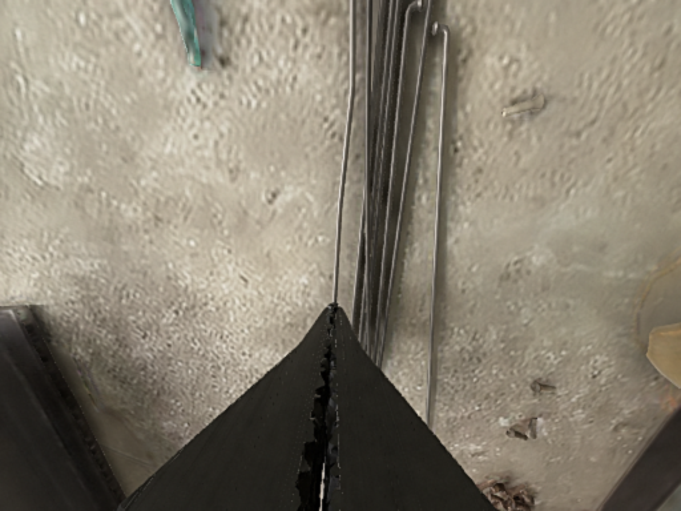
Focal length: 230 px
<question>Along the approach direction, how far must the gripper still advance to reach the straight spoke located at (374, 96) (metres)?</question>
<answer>Approx. 0.027 m.</answer>
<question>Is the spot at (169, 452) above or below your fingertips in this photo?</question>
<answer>In the photo, the spot at (169, 452) is below the fingertips.</answer>
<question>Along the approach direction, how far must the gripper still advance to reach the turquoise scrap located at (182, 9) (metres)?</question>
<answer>Approx. 0.029 m.</answer>
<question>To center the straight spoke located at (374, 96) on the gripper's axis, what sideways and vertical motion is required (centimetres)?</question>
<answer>Aligning the claw with the straight spoke located at (374, 96) in the tool frame takes 1.4 cm to the right and 8.2 cm up.</answer>
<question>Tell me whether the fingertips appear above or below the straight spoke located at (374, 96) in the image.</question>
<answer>The fingertips appear below the straight spoke located at (374, 96) in the image.</answer>
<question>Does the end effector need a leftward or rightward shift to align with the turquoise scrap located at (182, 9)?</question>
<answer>Going by the photo, left.</answer>
